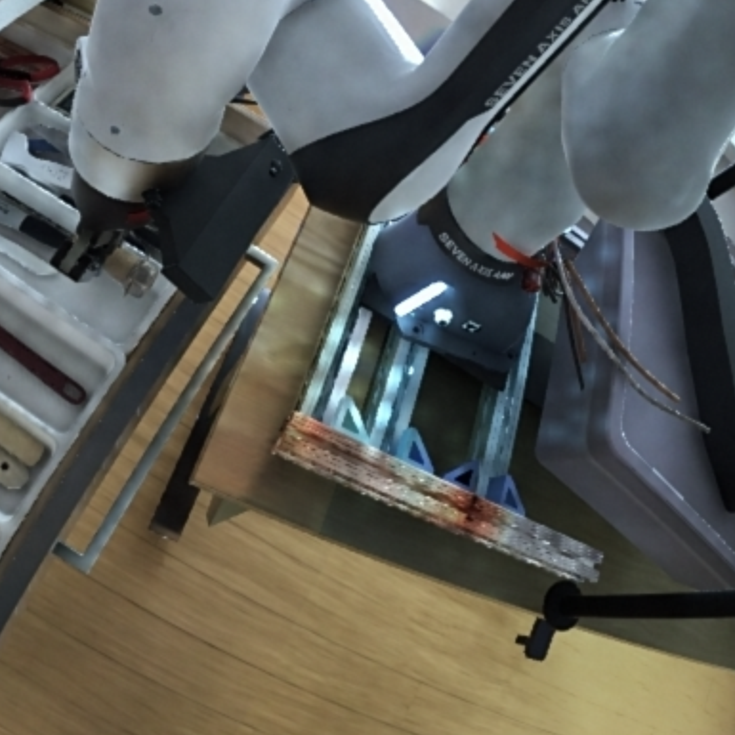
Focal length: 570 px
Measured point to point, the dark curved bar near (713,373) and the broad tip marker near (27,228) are 74 centimetres apart.
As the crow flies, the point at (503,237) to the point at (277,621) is 105 centimetres.
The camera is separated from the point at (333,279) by 65 centimetres.
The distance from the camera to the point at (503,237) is 49 centimetres.
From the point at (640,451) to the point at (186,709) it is 108 centimetres.
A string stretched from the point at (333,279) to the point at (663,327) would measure 39 centimetres.
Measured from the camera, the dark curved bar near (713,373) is 55 centimetres away.
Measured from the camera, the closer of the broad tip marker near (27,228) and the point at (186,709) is the broad tip marker near (27,228).
